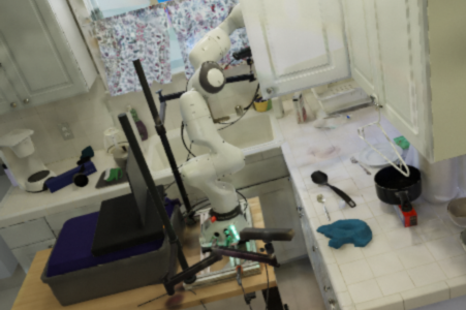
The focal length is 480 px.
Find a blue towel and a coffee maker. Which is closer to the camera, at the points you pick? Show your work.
Blue towel: at (354, 227), depth: about 188.9 cm
Coffee maker: at (27, 169), depth: about 295.7 cm
Compare the depths: 188.9 < 295.7
Answer: blue towel
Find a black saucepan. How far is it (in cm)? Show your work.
Position in the image: (397, 186)
Opposite edges: (376, 190), (422, 187)
Apparent size = sqrt((422 - 376)^2 + (190 - 187)^2) = 46 px
True size: about 17.8 cm
Depth = focal length * true size / apparent size = 480 * 17.8 / 46 = 185.7 cm
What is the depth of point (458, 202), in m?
1.86
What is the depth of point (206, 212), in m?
2.29
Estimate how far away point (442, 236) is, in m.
1.79
